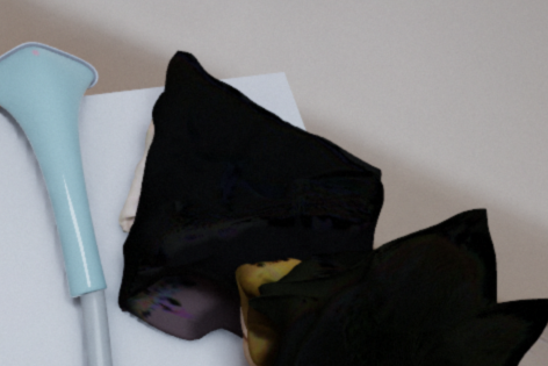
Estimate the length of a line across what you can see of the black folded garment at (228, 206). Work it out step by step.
Actual span ≈ 24.3 cm
Edges: (141, 185), (373, 241)
Apparent span = √((373 − 141)² + (241 − 185)²) = 239 px
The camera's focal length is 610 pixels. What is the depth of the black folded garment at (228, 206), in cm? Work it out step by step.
Distance from the camera = focal length × actual span / apparent span = 610 × 24.3 / 239 = 62.0 cm
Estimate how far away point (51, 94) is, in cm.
65.4
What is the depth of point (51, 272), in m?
0.632
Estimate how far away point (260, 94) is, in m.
0.795
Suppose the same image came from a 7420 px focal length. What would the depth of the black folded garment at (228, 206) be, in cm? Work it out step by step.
Distance from the camera = focal length × actual span / apparent span = 7420 × 24.3 / 239 = 754.4 cm
